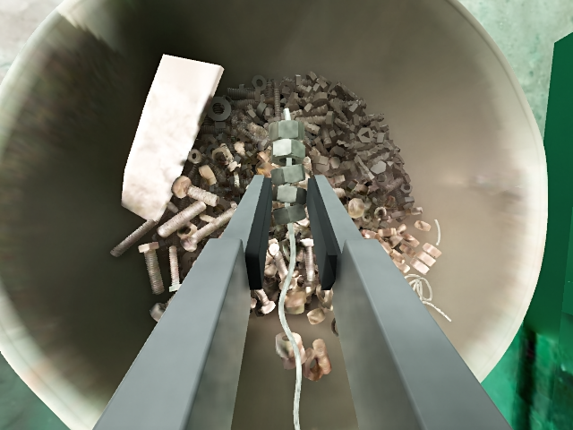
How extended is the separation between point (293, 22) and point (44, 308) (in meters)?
0.260

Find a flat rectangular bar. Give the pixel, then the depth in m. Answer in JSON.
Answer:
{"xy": [161, 131], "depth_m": 0.145}

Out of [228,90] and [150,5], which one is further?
[228,90]

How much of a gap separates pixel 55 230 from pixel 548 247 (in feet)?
1.592

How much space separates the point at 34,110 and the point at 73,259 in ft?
0.293

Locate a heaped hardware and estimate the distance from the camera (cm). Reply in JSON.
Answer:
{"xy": [267, 113], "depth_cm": 18.4}

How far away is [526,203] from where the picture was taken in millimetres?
138

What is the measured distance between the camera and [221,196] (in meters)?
0.184

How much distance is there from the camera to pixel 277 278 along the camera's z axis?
176 millimetres

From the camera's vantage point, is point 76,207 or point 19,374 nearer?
point 19,374

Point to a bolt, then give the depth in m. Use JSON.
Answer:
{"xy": [188, 242], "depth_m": 0.158}

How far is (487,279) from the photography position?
5.68 inches

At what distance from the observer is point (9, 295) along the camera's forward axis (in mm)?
97

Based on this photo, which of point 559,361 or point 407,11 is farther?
point 559,361

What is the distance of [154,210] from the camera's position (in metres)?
0.156

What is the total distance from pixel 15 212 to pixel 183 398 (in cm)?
16.6

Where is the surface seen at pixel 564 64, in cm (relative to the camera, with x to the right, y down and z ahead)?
(36.1, -19.4, 24.9)

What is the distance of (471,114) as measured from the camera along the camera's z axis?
6.24 inches

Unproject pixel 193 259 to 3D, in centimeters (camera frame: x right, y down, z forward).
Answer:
(-8.5, 4.1, 17.6)

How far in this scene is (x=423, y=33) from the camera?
0.491 feet
